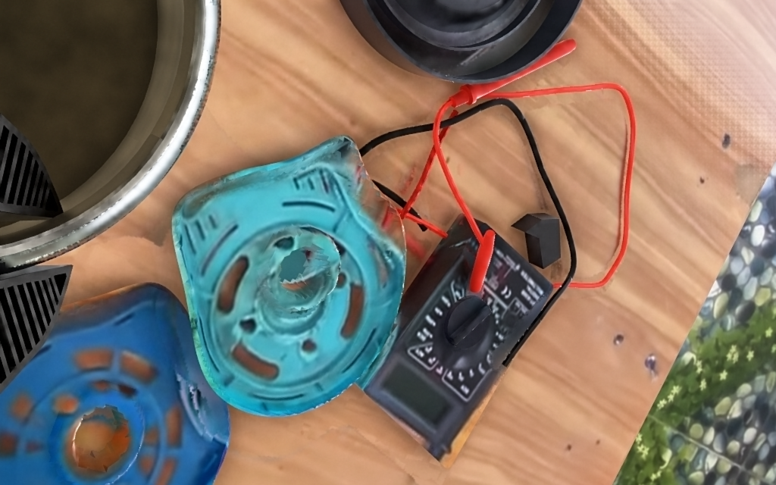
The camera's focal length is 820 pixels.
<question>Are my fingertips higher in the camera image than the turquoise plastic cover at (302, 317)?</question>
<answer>Yep.</answer>
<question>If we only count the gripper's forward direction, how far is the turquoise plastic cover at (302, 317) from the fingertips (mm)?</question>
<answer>About 243 mm.</answer>
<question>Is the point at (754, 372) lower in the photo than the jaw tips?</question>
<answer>Yep.</answer>
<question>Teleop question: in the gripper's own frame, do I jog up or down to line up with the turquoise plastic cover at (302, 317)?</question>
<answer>Move the gripper down.</answer>
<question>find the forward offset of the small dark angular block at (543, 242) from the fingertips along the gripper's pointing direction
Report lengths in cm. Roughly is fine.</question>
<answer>33 cm along the approach axis.</answer>
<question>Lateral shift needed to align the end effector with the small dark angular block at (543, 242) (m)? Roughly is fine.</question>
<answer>Estimate: 0.14 m to the right.</answer>
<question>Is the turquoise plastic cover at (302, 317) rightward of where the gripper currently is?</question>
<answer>Yep.</answer>
